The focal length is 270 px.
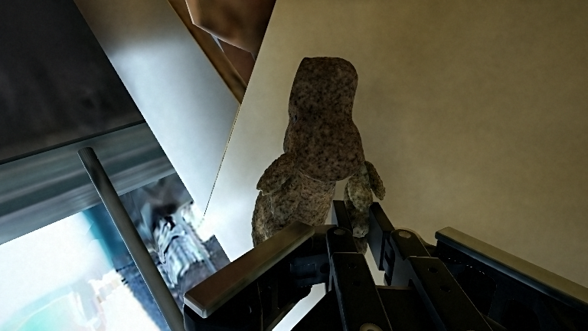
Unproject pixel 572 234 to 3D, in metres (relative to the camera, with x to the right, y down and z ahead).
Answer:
(0.147, 0.036, 0.144)

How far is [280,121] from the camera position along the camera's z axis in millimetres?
299

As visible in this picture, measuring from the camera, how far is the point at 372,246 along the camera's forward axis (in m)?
0.15

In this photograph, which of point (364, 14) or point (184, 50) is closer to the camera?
point (364, 14)

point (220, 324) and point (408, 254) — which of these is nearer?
point (220, 324)

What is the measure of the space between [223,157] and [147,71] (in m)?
0.31

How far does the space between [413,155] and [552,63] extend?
87 millimetres

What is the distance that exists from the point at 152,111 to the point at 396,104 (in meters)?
0.68

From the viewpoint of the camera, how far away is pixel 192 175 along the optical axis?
0.66 meters

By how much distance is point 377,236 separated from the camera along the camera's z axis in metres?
0.14

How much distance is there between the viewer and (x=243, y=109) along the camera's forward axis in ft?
1.14

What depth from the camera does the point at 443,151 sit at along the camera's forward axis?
177 mm

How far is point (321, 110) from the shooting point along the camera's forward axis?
0.15 metres

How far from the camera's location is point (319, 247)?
120mm

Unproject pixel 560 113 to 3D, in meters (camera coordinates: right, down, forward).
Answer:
(0.126, -0.024, 0.129)

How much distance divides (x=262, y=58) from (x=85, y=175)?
34.40 inches

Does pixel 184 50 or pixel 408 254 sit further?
pixel 184 50
